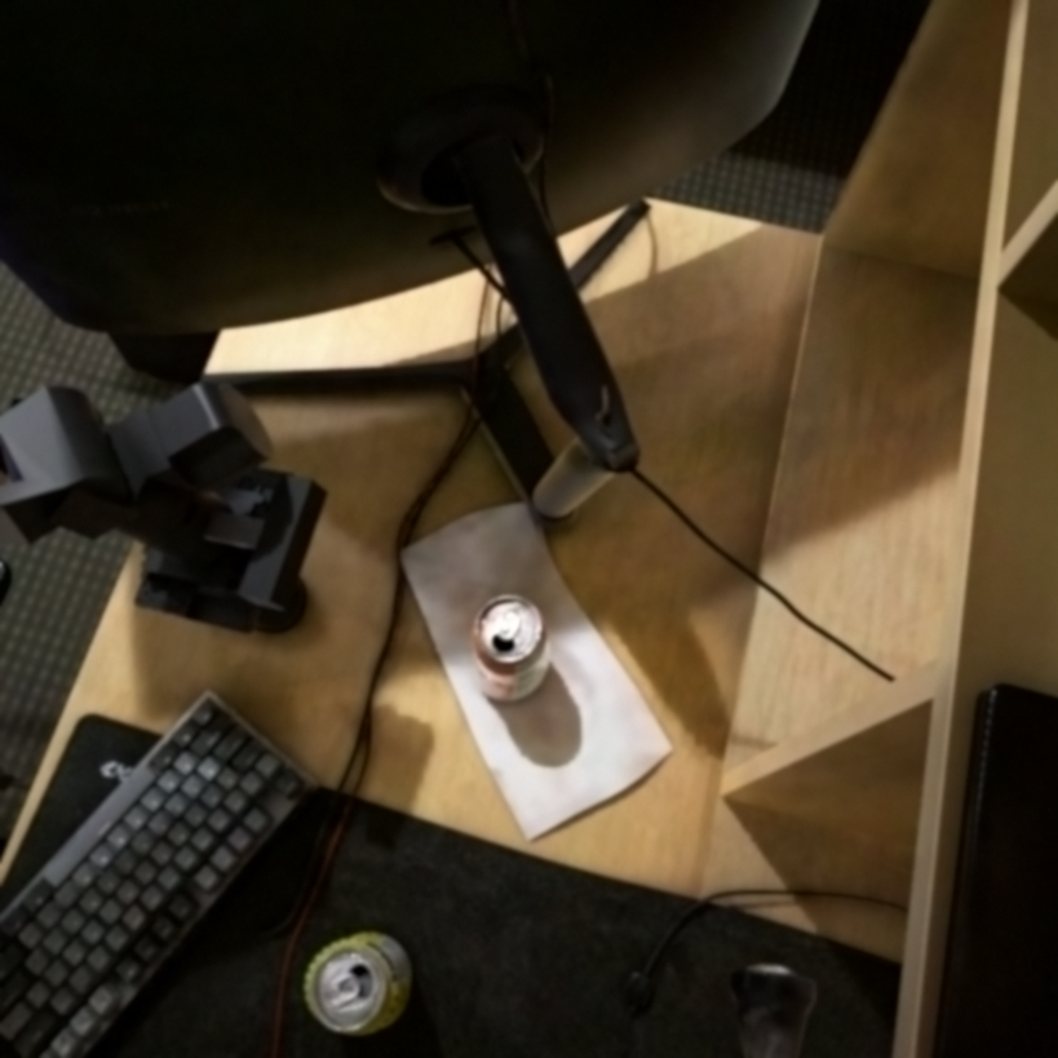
distance from camera to the black cable at [657, 493] (cm)? No need to be exact. Tell me briefly.
It's roughly 69 centimetres from the lens.

How far back from the lens is the yellow can at [360, 996] (cm)? No need to be exact. Tell me briefly.
Looks like 70 centimetres.

How wide is the drink can at [511, 626], so I know how far to open the claw (cm)? No need to be exact. Tell me briefly.
I'd put it at 6 centimetres.

Quick check: how far is the yellow can at [360, 996] from the black cable at [657, 493] (cm)? No need to be exact. Tell me briefly.
approx 41 centimetres

